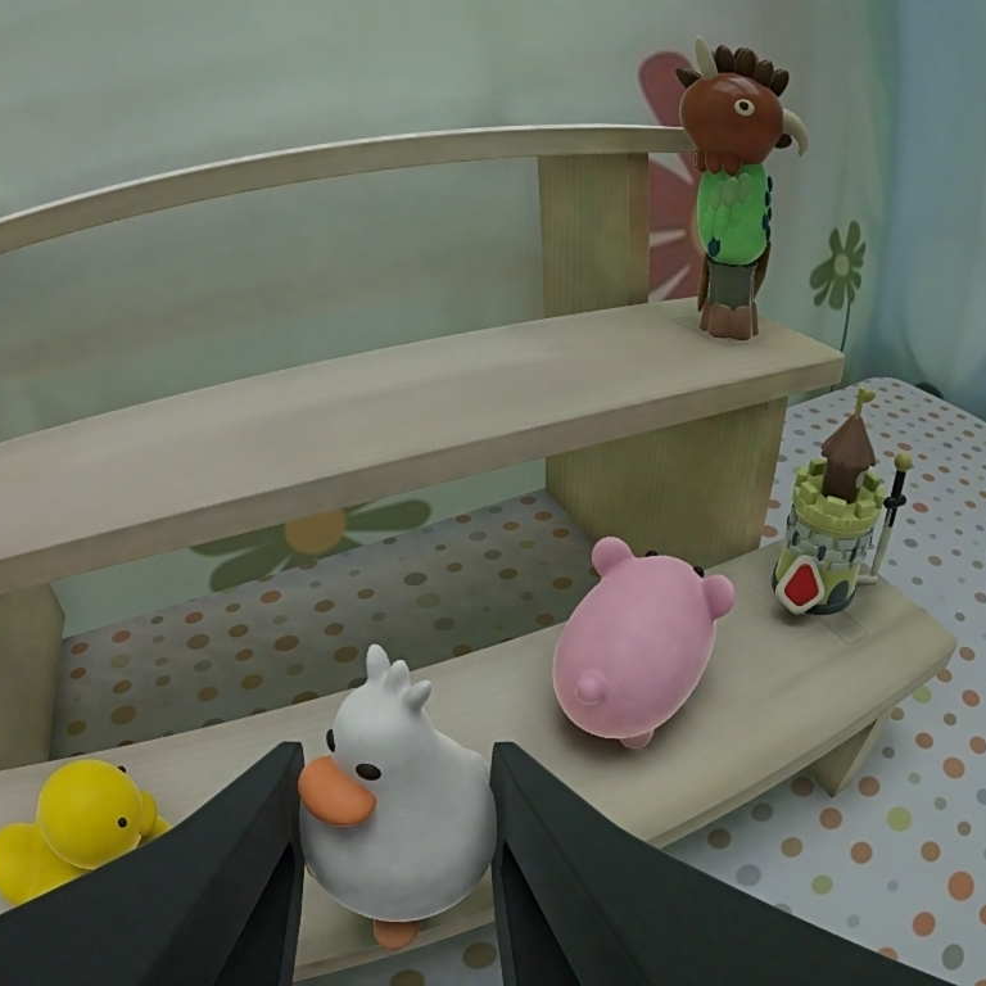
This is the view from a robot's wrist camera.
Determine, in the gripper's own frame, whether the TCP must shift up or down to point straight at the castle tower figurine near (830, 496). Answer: Up
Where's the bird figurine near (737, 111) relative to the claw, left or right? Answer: Right
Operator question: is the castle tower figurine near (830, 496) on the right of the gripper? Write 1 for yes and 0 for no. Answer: 1
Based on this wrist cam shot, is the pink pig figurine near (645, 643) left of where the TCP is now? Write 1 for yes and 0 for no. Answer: 0
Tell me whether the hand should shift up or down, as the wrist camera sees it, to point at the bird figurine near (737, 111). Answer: Up
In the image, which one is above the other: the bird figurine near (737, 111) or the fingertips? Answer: The bird figurine near (737, 111)
